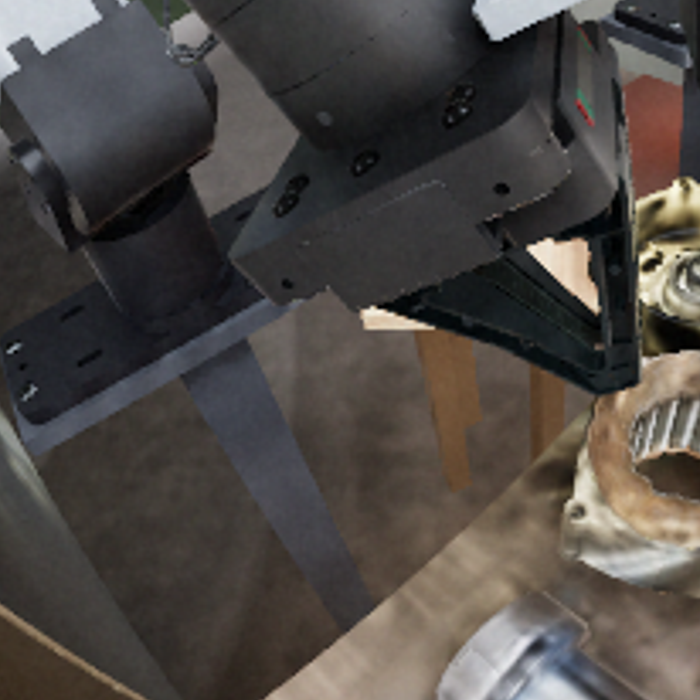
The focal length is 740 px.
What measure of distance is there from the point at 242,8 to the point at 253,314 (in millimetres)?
250

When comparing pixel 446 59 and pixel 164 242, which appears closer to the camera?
pixel 446 59

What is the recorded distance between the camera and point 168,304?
1.130 feet

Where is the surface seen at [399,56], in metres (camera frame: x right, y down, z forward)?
(0.009, -0.050, 0.120)

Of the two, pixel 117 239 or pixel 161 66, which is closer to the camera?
pixel 161 66

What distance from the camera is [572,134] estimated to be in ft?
0.35

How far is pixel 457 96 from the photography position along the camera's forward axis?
0.11m

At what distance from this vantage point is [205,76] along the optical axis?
290 mm

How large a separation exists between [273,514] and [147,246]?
0.846ft

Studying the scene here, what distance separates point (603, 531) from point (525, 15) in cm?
17.4

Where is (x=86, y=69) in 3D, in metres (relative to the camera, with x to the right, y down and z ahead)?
(-0.099, -0.104, 0.252)

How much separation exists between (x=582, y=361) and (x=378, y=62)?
98 millimetres

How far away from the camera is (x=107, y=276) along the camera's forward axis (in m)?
0.33

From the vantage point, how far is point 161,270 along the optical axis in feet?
1.08

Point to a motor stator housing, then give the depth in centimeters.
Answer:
(633,528), 22.3 centimeters

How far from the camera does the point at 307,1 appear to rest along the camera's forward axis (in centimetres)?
11.4

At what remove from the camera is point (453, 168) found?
105mm

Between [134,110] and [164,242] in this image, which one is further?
[164,242]
